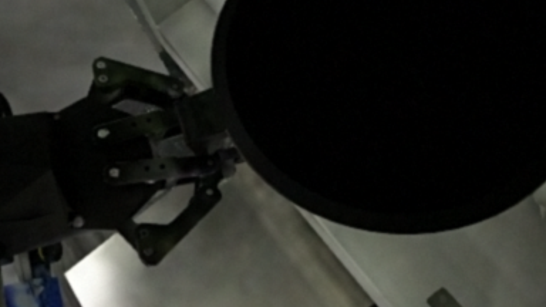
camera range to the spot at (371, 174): 239 millimetres
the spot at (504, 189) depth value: 159 millimetres
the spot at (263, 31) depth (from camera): 212 millimetres
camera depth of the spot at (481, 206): 157 millimetres
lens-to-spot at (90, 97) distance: 179 millimetres
